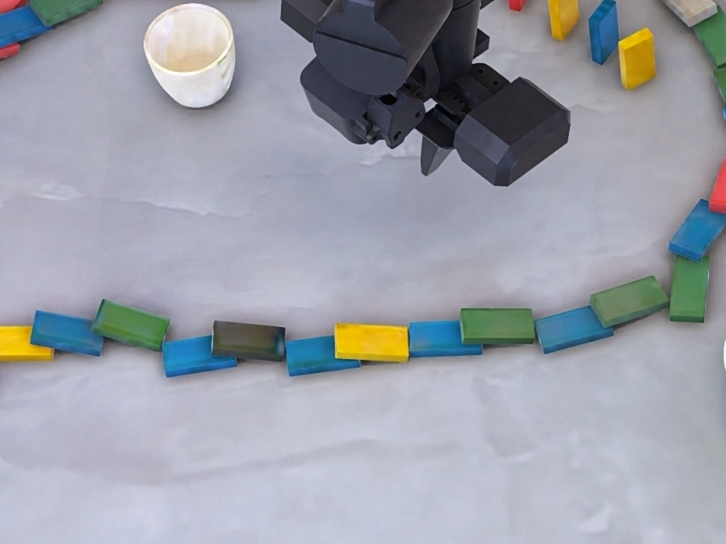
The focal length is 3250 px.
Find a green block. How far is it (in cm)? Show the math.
Location: (692, 300)
Edge pixels: (671, 287), (707, 290)
Size in pixels = √((707 − 671)² + (290 − 287)²) = 36 px
Physical size ≈ 2.2 cm
Depth = focal length × physical size / size in pixels = 3250 × 2.2 / 36 = 198.6 cm
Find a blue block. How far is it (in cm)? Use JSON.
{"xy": [20, 20], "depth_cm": 213.6}
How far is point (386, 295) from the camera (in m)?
2.000
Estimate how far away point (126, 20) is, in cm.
214.3
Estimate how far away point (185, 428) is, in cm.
196.6
